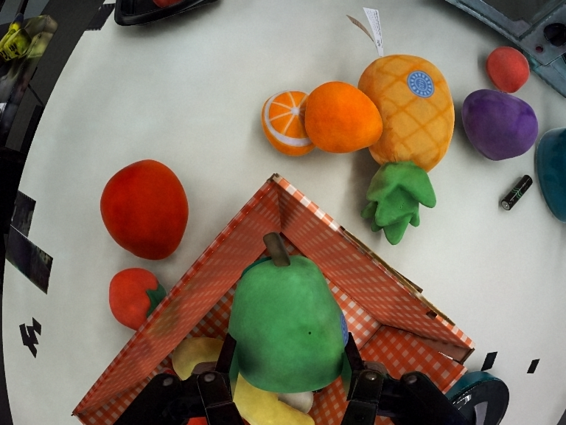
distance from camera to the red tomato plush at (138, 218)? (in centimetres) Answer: ~18.2 cm
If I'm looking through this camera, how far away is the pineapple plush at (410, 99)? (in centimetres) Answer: ~17.8 cm
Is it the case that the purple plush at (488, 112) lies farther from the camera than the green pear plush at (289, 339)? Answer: yes
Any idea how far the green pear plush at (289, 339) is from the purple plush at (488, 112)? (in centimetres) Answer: ~25.0 cm
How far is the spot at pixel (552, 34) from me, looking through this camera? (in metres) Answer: ~0.171 m
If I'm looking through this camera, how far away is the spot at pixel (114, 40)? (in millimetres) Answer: ~271 mm
